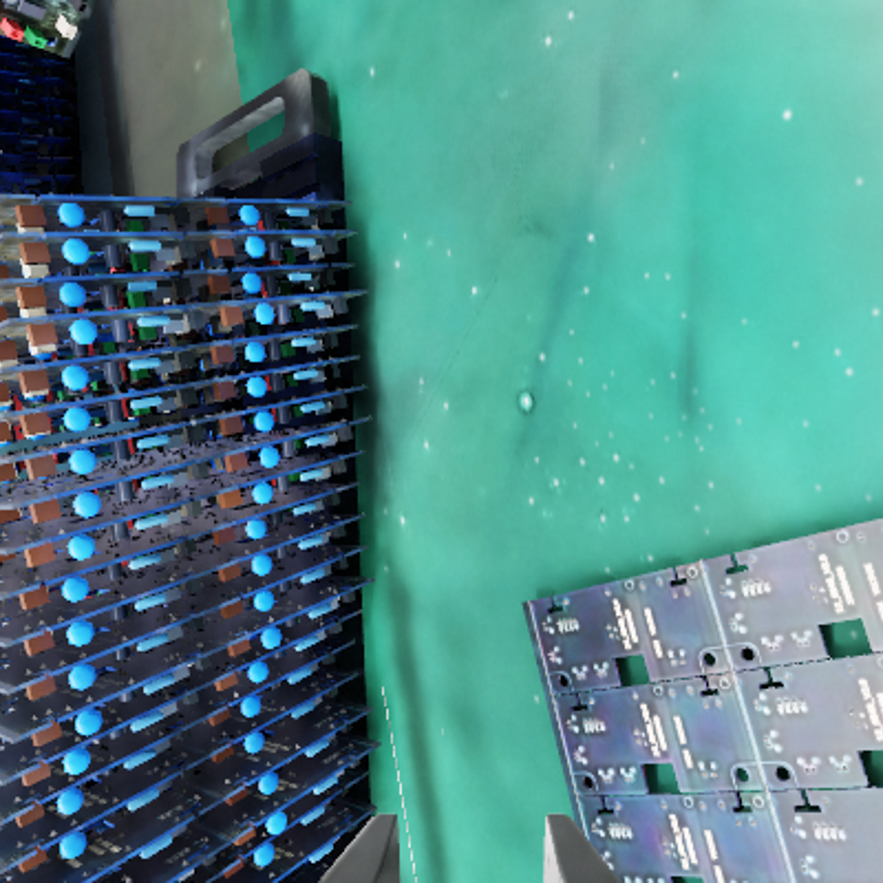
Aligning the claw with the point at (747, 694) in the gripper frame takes 94 mm right and 77 mm down.
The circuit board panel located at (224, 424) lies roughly 276 mm from the fingertips.
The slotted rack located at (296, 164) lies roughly 406 mm from the fingertips.
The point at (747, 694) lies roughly 200 mm from the fingertips.
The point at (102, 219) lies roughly 311 mm from the fingertips.
